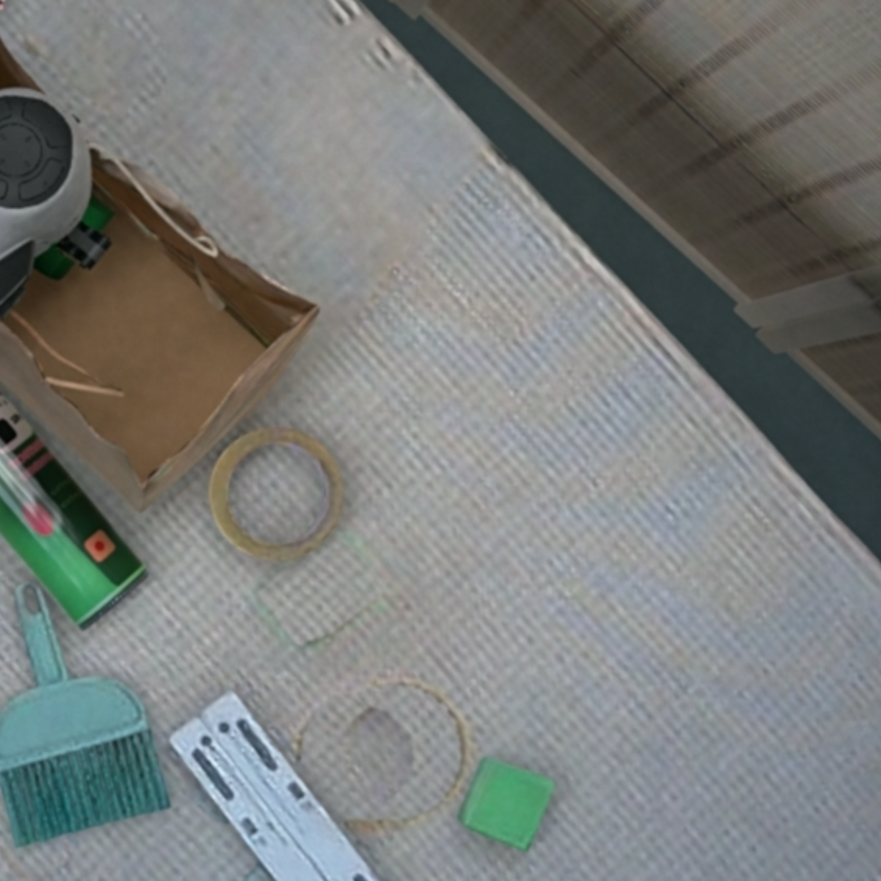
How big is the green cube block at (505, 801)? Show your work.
Physical size ≈ 5.9 cm
Opposite edges: (491, 837), (519, 767)
Size in the image = √((519 - 491)² + (837 - 767)²) = 75 px
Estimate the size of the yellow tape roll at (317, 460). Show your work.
Physical size ≈ 10.1 cm
Opposite edges: (208, 493), (342, 493)
Size in the image = 342 - 208 = 134 px
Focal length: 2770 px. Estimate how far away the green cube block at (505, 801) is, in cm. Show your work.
Distance = focal length × physical size / size in the image = 2770 × 5.9 / 75 = 217.9 cm
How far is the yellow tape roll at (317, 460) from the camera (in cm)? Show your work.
Distance = focal length × physical size / size in the image = 2770 × 10.1 / 134 = 208.8 cm
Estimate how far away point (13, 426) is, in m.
2.06
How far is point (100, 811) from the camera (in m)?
2.11
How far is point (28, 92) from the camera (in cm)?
164.6
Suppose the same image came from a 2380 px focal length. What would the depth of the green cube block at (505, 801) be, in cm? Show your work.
Distance = focal length × physical size / size in the image = 2380 × 5.9 / 75 = 187.2 cm
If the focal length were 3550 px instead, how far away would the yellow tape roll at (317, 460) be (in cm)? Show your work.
Distance = focal length × physical size / size in the image = 3550 × 10.1 / 134 = 267.6 cm
